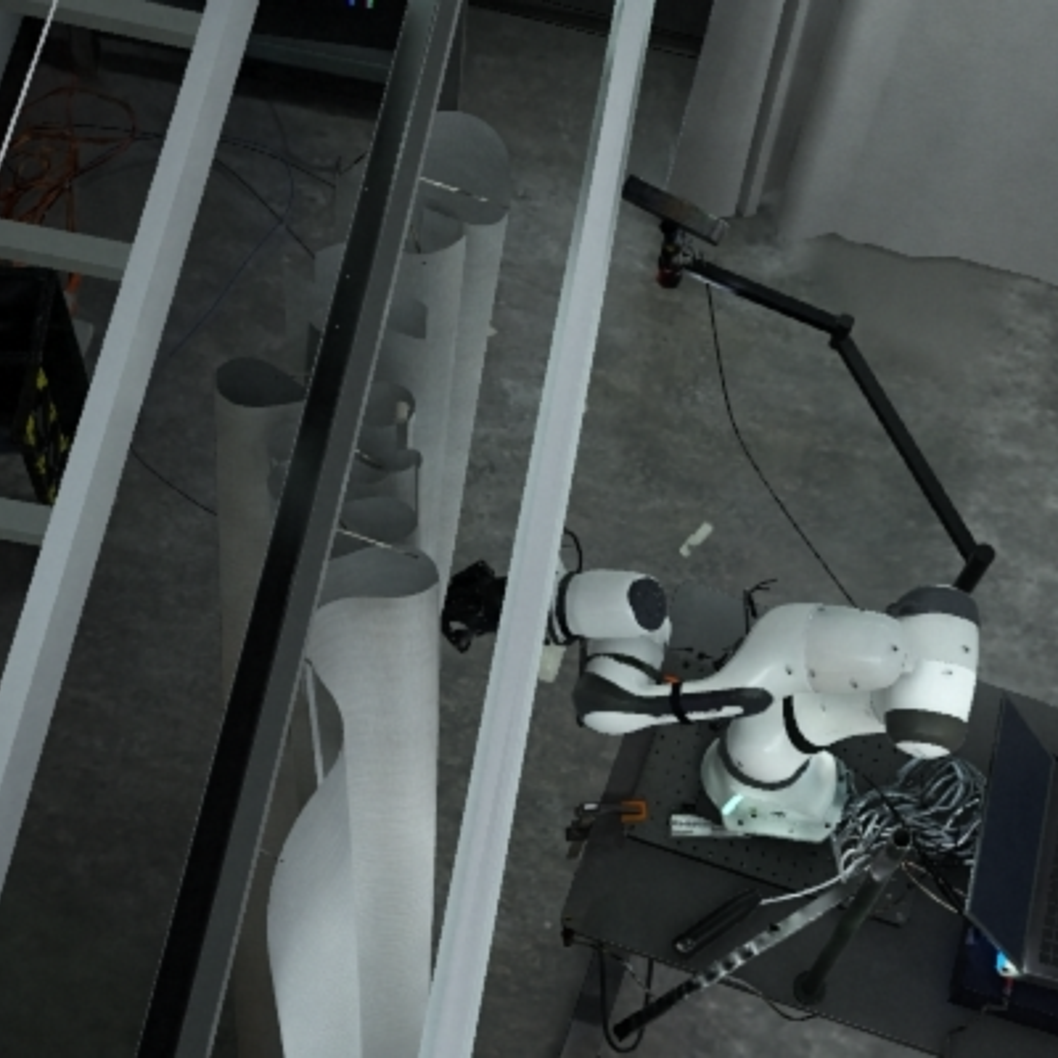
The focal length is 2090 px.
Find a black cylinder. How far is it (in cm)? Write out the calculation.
Position in the image: (699, 929)
Opposite edges: (675, 954), (758, 892)
Span in pixels = √((758 − 675)² + (954 − 892)²) = 104 px
Actual span ≈ 15.6 cm
Depth = focal length × actual span / span in pixels = 2090 × 15.6 / 104 = 313.5 cm
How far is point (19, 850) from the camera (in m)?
3.928
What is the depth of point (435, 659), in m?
1.801
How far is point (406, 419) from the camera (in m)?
1.739
